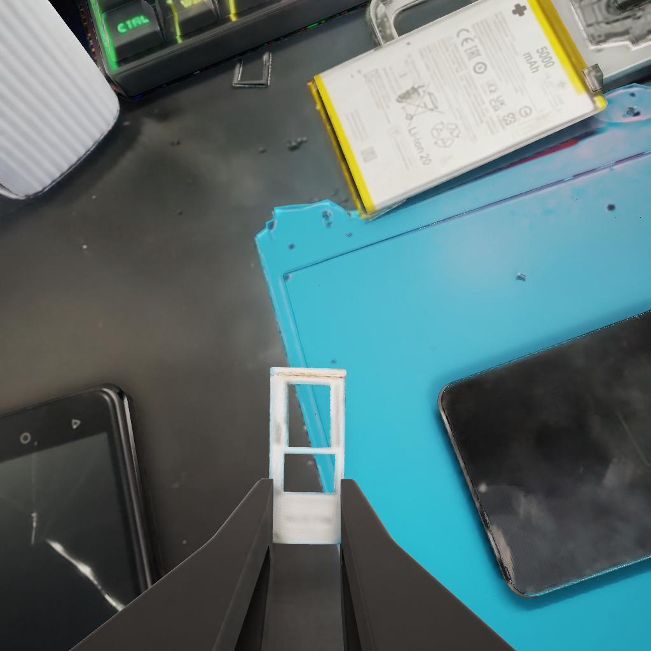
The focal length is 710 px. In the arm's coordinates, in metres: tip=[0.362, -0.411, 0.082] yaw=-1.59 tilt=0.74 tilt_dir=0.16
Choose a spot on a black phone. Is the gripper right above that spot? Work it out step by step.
Black phone: at (461, 463)
Spot straight below the gripper: (358, 501)
Error right in the image ≈ 0.037 m
Error up in the image ≈ 0.013 m
Image right, in the arm's axes = (cos(yaw), sin(yaw)) = (cos(-1.59), sin(-1.59)) = (-0.019, -1.000)
Image up, in the arm's axes = (-sin(yaw), cos(yaw)) = (1.000, -0.019)
Move = error right * image right + error up * image up = 0.037 * (-0.019, -1.000) + 0.013 * (1.000, -0.019) = (0.012, -0.037) m
Goal = tip + move = (0.362, -0.411) + (0.012, -0.037) = (0.374, -0.448) m
Length of the move = sqrt(0.012^2 + (-0.037)^2) = 0.039 m
Lined up (within 0.02 m)? 0.039 >= 0.02, so no
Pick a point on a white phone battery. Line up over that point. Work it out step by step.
White phone battery: at (477, 55)
Spot straight below the gripper: (358, 501)
Error right in the image ≈ 0.050 m
Error up in the image ≈ 0.170 m
Image right, in the arm's axes = (cos(yaw), sin(yaw)) = (cos(-1.59), sin(-1.59)) = (-0.019, -1.000)
Image up, in the arm's axes = (-sin(yaw), cos(yaw)) = (1.000, -0.019)
Move = error right * image right + error up * image up = 0.050 * (-0.019, -1.000) + 0.170 * (1.000, -0.019) = (0.169, -0.053) m
Goal = tip + move = (0.362, -0.411) + (0.169, -0.053) = (0.531, -0.464) m
Length of the move = sqrt(0.169^2 + (-0.053)^2) = 0.177 m
Already lined up (within 0.02 m)? 0.177 >= 0.02, so no
